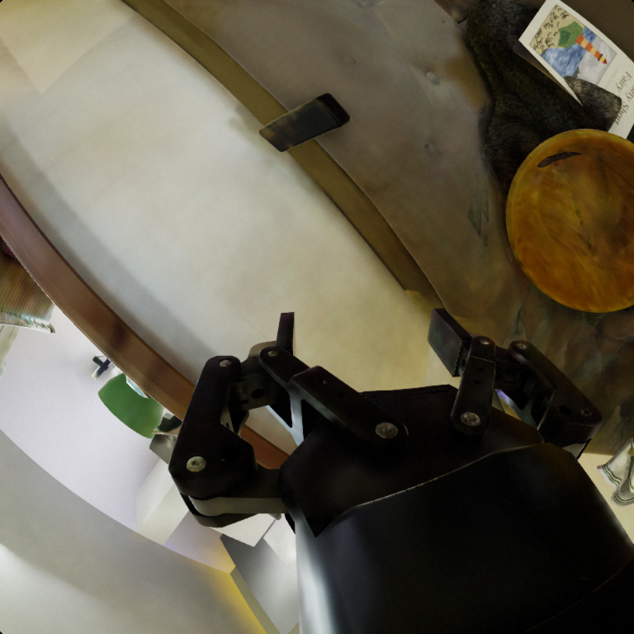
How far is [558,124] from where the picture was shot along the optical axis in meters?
0.29

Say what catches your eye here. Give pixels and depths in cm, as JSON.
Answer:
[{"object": "book", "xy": [545, 54], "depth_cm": 21.8}, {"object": "black block", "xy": [285, 134], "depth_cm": 32.1}, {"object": "yellow bowl", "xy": [575, 201], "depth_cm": 36.7}]

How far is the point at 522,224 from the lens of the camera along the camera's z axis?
0.41 metres

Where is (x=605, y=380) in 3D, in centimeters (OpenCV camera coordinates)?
(70.9, 15.7, 50.8)

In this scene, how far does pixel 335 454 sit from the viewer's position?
0.247 feet

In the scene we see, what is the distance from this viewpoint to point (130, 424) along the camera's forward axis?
825mm

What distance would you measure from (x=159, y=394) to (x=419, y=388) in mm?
241

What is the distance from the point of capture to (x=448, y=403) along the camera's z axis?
9.1cm

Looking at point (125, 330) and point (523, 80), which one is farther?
point (523, 80)

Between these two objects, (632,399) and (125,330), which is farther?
(632,399)

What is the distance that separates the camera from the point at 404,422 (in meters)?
0.09

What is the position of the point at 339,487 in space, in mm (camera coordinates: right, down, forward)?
(5, 41, 65)

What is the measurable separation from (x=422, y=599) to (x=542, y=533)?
0.062ft

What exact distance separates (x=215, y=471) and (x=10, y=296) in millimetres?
357

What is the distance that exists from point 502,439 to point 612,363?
80.8cm

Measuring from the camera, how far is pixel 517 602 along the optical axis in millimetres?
20

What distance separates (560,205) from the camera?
39.1cm

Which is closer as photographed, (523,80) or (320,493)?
(320,493)
